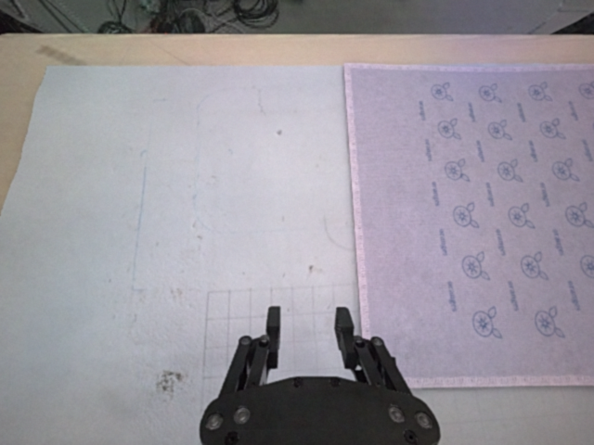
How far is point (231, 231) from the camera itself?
0.25m

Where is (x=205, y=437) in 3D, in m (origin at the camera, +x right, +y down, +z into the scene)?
(-0.033, 0.076, 0.089)

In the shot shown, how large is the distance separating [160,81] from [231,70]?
84 millimetres

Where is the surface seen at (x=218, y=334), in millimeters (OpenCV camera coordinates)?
(-70, 100, 223)

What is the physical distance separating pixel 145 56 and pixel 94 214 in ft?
0.74

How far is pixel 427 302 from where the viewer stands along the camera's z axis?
0.23 m

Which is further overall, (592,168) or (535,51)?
(535,51)

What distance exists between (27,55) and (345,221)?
454 millimetres

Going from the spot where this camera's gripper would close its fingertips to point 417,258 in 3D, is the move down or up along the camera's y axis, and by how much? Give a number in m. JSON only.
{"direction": "up", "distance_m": 0.029}

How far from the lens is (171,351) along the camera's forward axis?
0.715 ft

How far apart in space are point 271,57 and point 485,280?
1.193 ft

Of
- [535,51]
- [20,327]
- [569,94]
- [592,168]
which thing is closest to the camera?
[20,327]

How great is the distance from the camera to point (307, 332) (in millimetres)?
226

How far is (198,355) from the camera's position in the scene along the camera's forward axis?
0.22 meters

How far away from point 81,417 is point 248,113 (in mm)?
319

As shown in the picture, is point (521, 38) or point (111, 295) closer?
point (111, 295)

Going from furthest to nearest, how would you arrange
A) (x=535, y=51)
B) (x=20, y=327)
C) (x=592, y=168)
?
1. (x=535, y=51)
2. (x=592, y=168)
3. (x=20, y=327)

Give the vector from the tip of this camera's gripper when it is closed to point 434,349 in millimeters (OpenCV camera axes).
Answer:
(116, 50, 61)

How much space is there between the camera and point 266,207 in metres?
0.26

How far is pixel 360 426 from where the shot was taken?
9.3 cm

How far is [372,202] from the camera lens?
0.851 feet

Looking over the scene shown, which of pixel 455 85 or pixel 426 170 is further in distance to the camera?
pixel 455 85

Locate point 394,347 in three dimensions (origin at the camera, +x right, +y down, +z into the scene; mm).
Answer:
(87, 111, 222)

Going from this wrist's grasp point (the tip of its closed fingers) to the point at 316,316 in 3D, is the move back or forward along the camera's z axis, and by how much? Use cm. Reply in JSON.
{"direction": "forward", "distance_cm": 6.8}

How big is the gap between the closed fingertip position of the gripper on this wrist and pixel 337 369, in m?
0.09

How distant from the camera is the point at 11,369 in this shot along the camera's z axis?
0.690 feet

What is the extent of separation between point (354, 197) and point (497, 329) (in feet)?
0.58
